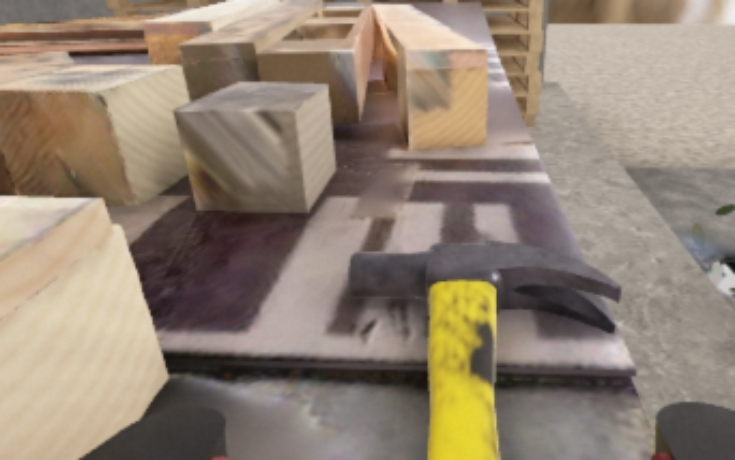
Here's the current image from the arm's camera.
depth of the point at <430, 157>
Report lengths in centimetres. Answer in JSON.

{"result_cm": 43.4}

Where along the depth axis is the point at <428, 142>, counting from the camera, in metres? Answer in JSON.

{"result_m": 0.450}

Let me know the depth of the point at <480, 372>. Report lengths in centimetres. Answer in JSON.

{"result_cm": 17.7}

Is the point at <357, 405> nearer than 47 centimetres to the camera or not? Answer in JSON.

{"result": true}

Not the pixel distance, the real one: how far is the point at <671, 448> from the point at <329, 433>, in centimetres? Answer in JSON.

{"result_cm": 12.1}

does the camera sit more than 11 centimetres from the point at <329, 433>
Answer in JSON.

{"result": true}

